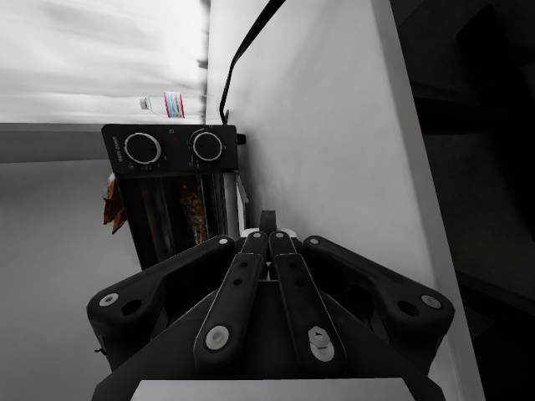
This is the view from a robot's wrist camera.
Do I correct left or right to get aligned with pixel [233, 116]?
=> left
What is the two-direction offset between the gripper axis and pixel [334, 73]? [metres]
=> 0.044 to the right; 0.105 up
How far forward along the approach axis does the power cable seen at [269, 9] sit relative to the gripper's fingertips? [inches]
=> 1.1
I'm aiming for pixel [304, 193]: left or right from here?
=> right
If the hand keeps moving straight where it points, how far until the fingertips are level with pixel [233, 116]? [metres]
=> 0.287
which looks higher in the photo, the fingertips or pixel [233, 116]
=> pixel [233, 116]
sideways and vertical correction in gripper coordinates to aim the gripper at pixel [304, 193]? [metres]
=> 0.035 to the right; 0.015 up
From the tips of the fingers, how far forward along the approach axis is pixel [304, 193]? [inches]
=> 1.2
